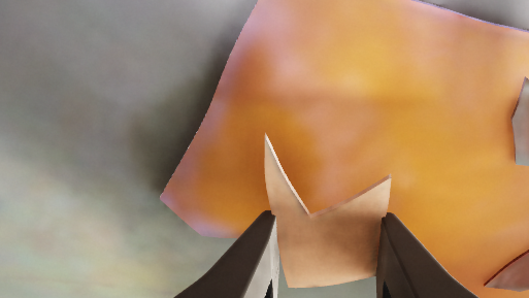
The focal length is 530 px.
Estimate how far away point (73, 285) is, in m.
0.151
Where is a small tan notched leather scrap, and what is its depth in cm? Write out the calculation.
Pixel: (312, 245)
Endpoints: (271, 210), (386, 210)
Span in the image = 386 - 271 = 115 px
True span ≈ 2.3 cm
Depth = focal length × true span / span in the image = 530 × 2.3 / 115 = 10.6 cm
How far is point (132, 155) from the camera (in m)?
0.126
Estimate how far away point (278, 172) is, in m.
0.102
